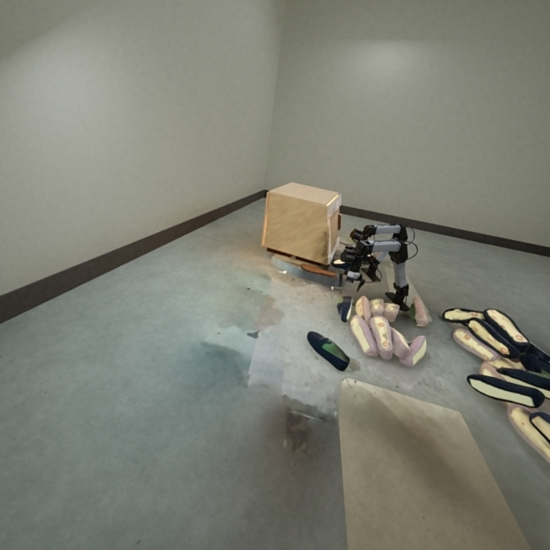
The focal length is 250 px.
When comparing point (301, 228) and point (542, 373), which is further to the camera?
point (301, 228)

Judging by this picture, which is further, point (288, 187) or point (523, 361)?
point (288, 187)

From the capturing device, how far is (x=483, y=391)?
105.1cm

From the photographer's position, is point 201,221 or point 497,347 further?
point 201,221

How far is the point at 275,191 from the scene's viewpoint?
1701 millimetres

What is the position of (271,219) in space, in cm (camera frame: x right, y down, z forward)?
(-2.8, -39.7, 176.6)

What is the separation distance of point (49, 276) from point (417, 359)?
5.886ft

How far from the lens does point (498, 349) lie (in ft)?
3.847

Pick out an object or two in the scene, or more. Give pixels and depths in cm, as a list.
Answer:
- large tan box [314,228]: 167.3 cm
- navy shoe [341,360]: 105.7 cm
- lilac shoe [361,336]: 122.0 cm

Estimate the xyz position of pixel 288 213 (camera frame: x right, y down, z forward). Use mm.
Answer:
(96, -425, 1695)

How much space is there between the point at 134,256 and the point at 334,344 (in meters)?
1.401

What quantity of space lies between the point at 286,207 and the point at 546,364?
4.932ft

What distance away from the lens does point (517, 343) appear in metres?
1.126

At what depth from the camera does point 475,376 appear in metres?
1.069

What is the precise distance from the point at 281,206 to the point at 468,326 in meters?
1.298

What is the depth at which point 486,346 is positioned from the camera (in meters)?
1.226

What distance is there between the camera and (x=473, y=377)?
107.4 cm

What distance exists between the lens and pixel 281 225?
1758mm
